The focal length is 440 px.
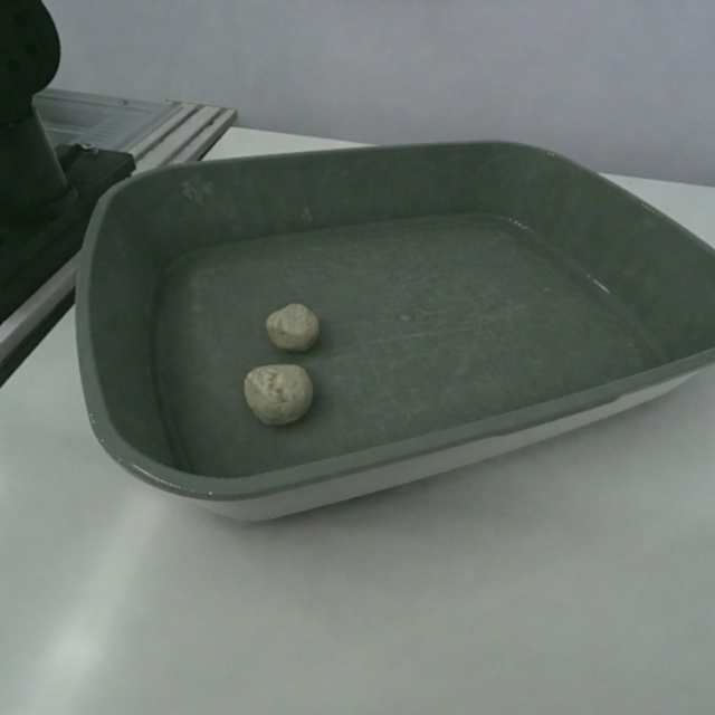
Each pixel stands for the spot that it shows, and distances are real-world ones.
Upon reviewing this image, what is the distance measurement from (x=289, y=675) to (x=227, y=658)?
0.080 feet

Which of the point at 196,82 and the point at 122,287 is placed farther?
the point at 196,82

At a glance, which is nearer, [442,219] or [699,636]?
[699,636]

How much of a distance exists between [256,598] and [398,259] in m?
0.255

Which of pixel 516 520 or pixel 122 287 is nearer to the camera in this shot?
pixel 516 520

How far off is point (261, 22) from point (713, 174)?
0.551 meters

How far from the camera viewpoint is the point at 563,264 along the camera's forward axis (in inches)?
14.36

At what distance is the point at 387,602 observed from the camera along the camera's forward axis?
0.185 m

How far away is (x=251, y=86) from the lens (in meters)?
0.536

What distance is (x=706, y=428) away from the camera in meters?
0.262

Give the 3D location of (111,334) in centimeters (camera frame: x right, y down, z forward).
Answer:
(-11.7, -1.1, 21.2)

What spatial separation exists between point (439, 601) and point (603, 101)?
548mm

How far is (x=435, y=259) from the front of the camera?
0.355 m

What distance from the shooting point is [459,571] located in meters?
0.196

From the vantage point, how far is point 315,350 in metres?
0.277

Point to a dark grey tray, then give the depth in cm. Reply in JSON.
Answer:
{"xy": [560, 272], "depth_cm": 35.6}

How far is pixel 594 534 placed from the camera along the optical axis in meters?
0.212

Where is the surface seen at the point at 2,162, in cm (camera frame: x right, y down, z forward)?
(-22.0, -12.1, 27.6)
